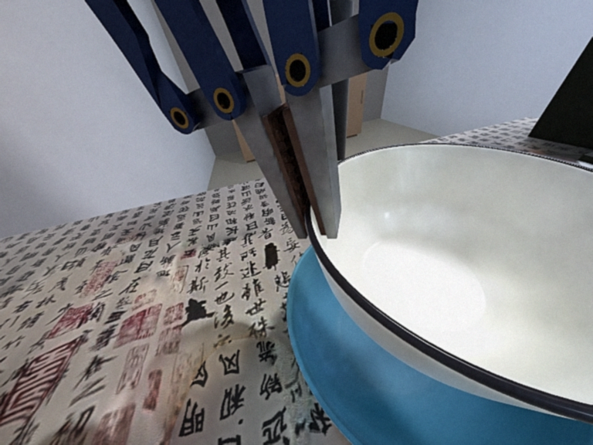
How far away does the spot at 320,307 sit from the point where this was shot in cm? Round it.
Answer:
16 centimetres.
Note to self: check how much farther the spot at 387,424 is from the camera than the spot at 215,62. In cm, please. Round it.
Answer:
6 centimetres.
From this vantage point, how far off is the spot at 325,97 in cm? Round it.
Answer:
6 centimetres.
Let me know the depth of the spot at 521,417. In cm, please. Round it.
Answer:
9 centimetres.
